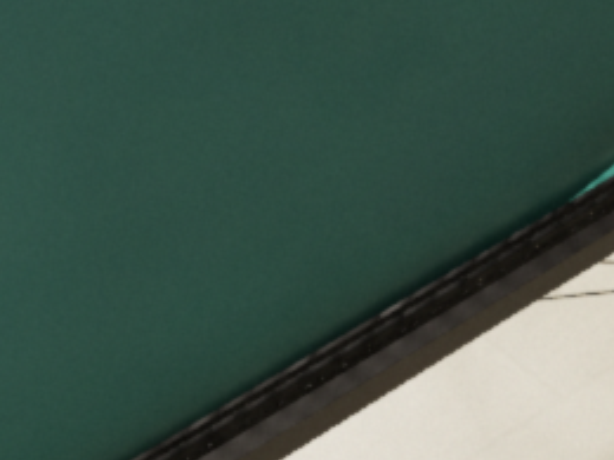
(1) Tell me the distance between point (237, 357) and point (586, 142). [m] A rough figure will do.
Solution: 0.4 m
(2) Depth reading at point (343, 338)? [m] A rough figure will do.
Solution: 2.3 m
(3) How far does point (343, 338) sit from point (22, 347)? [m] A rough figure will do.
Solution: 0.4 m
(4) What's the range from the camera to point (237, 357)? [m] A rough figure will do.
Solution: 2.2 m
